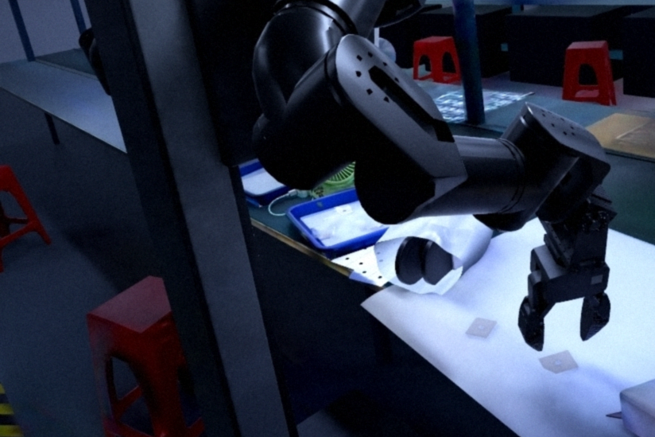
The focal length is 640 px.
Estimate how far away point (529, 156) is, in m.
0.629
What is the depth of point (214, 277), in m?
0.830
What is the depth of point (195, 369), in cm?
95.4
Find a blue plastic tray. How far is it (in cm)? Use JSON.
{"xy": [298, 212], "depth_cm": 146.0}
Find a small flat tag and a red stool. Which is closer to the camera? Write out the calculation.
Small flat tag: pixel (564, 367), depth ≈ 89.3 cm
Red stool: pixel (141, 340), depth ≈ 159.8 cm
Comparison: 89.3 < 159.8
Closer to the camera: small flat tag
